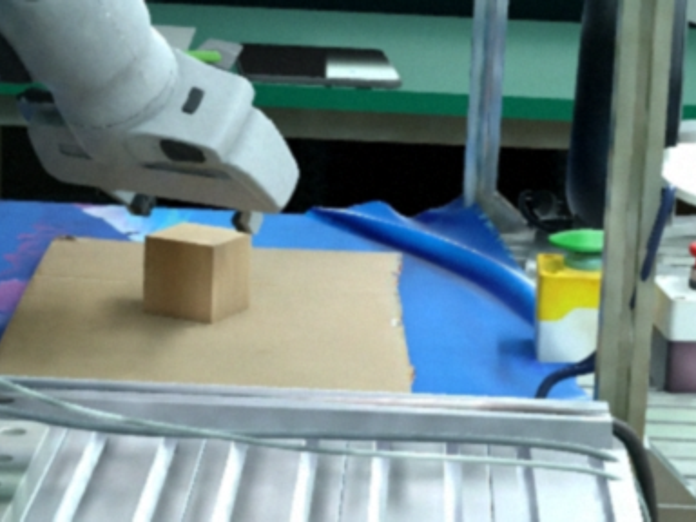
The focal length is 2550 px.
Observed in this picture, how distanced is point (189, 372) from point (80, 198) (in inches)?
55.43

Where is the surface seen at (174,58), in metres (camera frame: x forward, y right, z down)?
(1.760, -0.119, -0.139)

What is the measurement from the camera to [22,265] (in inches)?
82.04

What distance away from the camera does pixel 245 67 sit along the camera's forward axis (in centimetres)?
301.6

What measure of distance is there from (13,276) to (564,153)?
173.2cm

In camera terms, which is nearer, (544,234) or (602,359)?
(602,359)

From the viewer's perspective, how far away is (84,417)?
1.49 metres

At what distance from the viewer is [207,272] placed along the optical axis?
187.8 cm

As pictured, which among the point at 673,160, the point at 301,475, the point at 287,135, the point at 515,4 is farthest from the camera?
the point at 515,4

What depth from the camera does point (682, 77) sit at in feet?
6.80

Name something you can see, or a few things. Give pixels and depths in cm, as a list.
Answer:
- emergency stop button [691,319]: 177.7 cm
- wooden block [205,256]: 187.6 cm

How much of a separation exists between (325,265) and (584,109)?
9.74 inches

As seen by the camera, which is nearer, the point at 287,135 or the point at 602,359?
the point at 602,359

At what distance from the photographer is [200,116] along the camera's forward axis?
5.699ft

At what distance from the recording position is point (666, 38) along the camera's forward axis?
148.4cm

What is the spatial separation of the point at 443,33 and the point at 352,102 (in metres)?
0.52

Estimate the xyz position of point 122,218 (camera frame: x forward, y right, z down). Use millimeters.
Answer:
(2276, -201, -38)

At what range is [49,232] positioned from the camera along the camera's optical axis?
7.241 ft
